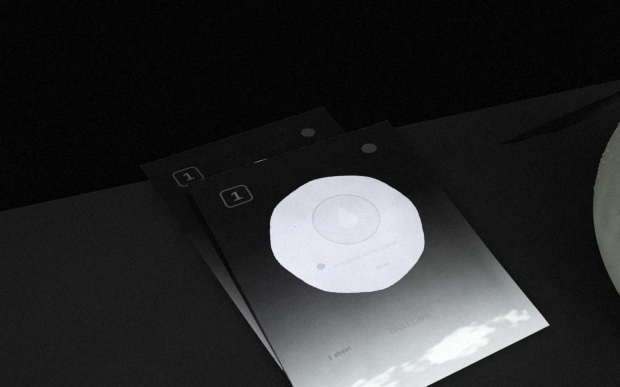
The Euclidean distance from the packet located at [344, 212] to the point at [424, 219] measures 4.6 cm.
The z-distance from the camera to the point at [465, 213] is 38.3 cm.
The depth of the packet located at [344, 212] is 34.1 cm.
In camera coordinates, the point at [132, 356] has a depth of 30.4 cm.
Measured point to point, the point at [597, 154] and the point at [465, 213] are 12.2 cm apart.
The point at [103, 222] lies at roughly 37.3 cm from the camera.
